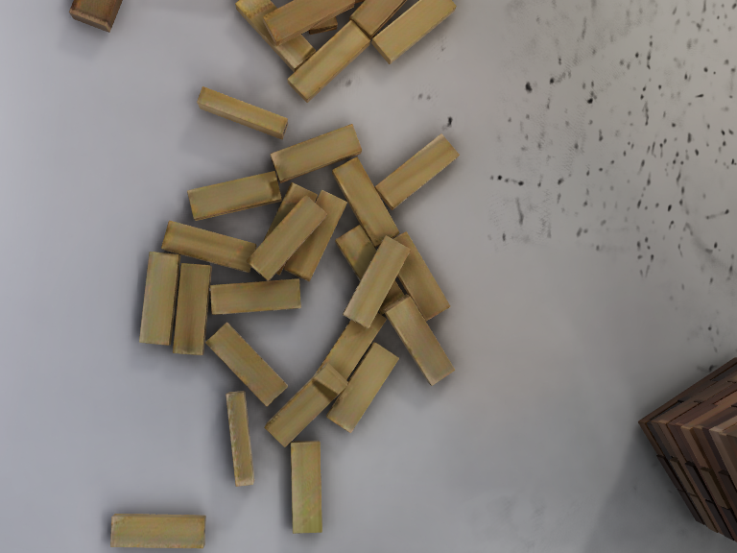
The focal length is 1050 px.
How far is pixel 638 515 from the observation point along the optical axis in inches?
23.89

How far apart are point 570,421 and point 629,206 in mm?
131

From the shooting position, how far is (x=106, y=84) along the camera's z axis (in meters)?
0.60

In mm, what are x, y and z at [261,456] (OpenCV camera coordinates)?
(-61, 102, 594)

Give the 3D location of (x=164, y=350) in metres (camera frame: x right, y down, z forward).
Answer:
(-0.116, 0.042, 0.594)

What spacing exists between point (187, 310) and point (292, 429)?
89mm

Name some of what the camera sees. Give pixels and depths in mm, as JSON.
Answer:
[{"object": "light block", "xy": [353, 188], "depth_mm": 597}, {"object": "tower block", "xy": [724, 394], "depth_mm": 553}]

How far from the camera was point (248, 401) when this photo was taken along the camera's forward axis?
59.6cm

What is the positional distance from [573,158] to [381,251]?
13.0 cm

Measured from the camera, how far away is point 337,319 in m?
0.60

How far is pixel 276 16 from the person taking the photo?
1.937ft

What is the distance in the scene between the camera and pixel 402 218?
608 millimetres

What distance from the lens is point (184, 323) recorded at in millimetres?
586

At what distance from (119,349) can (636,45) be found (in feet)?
1.15

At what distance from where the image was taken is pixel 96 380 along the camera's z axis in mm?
591
